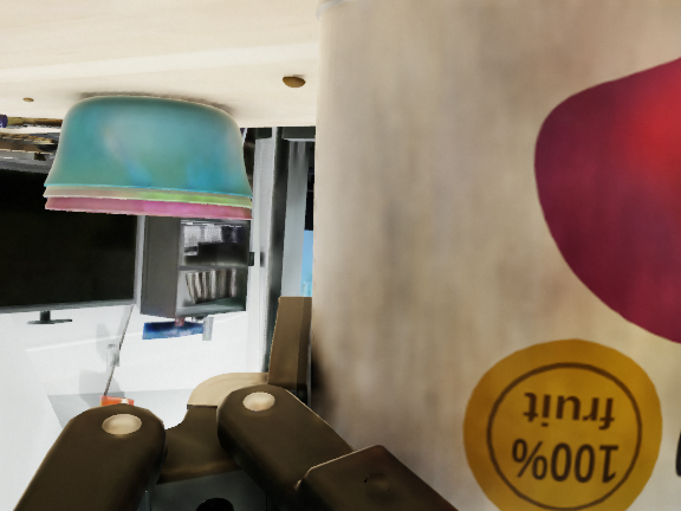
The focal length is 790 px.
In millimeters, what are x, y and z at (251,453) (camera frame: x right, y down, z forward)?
(-12, 26, 102)

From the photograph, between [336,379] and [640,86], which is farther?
[336,379]

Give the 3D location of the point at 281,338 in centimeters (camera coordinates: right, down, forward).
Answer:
(-1.0, 1.4, 13.4)

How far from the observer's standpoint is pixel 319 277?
0.424 feet

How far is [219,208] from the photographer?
430 millimetres

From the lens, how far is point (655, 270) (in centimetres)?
10.3

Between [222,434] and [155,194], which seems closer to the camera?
[222,434]

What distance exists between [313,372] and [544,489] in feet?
0.144

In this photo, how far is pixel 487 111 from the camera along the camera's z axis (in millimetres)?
102

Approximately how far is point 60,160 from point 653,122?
1.259 ft

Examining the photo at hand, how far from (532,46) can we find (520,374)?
0.042 m

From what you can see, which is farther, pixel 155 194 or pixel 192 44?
pixel 155 194

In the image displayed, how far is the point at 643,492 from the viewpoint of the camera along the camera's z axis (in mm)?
108

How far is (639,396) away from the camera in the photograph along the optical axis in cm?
10.5

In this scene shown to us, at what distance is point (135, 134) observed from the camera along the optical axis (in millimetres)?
413

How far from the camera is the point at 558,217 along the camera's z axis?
101 mm

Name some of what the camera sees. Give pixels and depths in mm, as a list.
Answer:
- stacked bowls (148, 193): 410 mm
- purple bowl (67, 205): 418 mm

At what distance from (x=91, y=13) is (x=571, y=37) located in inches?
8.11
